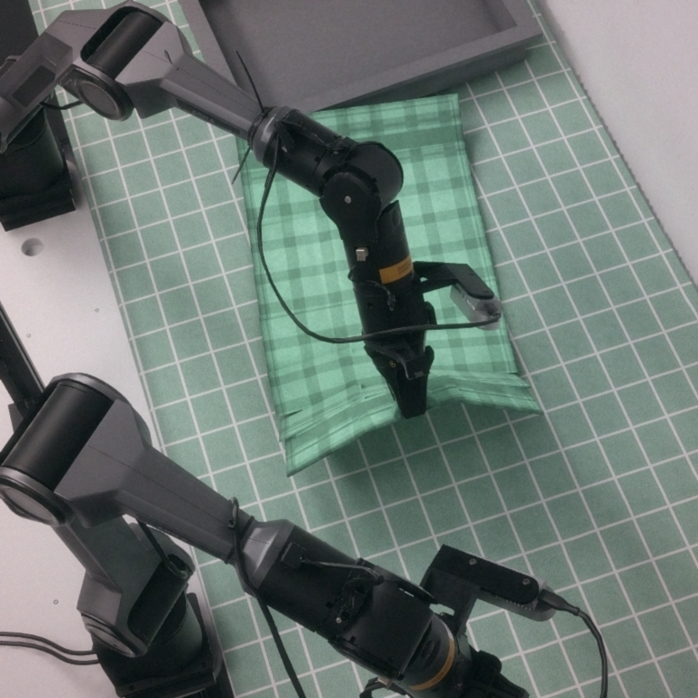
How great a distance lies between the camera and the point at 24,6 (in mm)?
2308

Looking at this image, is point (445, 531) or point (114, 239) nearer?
point (445, 531)

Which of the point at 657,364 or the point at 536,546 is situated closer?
the point at 536,546

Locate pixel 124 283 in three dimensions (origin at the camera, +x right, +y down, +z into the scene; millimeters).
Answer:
(-254, -74, 1573)

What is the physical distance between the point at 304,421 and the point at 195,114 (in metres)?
0.338

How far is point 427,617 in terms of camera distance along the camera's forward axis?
940 mm

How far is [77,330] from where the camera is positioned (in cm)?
154.9

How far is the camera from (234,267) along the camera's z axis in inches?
61.93

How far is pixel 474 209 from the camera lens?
1584 mm

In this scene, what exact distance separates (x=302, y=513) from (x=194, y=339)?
0.243 metres

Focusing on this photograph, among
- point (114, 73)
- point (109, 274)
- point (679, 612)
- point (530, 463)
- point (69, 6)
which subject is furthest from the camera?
point (69, 6)

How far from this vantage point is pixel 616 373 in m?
1.473

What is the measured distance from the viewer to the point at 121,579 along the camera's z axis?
114.9cm

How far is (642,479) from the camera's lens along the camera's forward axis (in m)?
1.409

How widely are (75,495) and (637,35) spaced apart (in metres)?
0.842

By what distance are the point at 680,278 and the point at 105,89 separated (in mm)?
663

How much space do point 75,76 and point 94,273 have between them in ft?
1.210

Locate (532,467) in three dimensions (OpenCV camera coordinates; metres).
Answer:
(0.187, 0.121, 1.423)

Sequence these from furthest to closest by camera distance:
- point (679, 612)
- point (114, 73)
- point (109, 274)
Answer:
point (109, 274), point (679, 612), point (114, 73)

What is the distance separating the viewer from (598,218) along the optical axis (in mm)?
1575

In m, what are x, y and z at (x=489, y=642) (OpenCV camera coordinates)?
(0.134, 0.281, 1.334)

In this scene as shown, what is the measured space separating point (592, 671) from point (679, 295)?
435 millimetres

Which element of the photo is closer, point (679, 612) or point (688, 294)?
point (679, 612)
